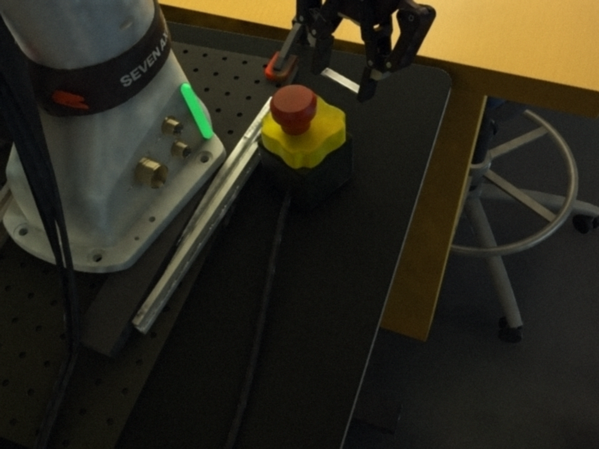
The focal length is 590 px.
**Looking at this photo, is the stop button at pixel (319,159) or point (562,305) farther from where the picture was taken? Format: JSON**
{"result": "point (562,305)"}

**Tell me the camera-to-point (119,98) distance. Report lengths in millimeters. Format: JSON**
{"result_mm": 463}

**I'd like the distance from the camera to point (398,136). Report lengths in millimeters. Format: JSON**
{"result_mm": 610}

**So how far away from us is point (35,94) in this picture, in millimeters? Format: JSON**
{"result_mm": 448}

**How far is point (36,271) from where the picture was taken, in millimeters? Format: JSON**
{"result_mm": 550}

